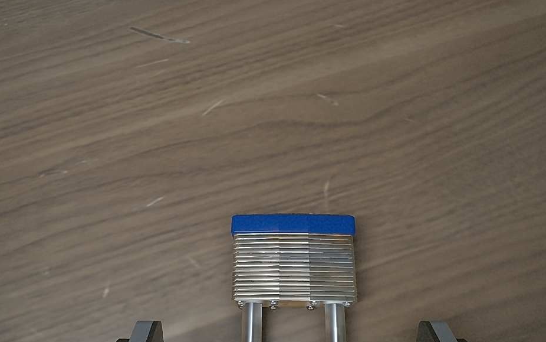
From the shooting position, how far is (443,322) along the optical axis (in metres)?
0.13

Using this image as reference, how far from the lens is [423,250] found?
202mm

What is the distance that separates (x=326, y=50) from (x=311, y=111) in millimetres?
43

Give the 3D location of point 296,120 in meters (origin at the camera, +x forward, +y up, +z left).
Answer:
(0.232, 0.027, -0.012)

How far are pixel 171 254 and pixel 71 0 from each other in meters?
0.18

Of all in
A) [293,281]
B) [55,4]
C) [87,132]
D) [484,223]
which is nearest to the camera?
[293,281]

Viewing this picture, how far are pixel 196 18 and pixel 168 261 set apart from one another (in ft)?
0.49

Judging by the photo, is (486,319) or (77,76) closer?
(486,319)

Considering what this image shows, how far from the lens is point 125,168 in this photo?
0.719ft

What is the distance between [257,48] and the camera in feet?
0.83

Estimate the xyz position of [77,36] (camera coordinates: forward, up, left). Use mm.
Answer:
(256, 79, 116)

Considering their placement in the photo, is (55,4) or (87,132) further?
(55,4)

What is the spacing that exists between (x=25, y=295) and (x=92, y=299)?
31mm

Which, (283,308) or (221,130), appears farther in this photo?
(221,130)

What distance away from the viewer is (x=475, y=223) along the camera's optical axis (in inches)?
8.18

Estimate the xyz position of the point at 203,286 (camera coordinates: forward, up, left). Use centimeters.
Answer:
(19.4, -5.2, 3.1)

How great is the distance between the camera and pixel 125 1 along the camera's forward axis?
0.883 feet

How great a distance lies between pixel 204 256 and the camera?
0.655ft

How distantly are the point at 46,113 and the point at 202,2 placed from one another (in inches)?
4.45

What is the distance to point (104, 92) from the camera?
9.42 inches

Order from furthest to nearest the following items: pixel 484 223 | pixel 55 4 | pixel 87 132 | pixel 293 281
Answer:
pixel 55 4 → pixel 87 132 → pixel 484 223 → pixel 293 281

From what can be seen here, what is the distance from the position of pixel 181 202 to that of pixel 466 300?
0.14 m

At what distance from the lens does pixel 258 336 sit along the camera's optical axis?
0.17 m
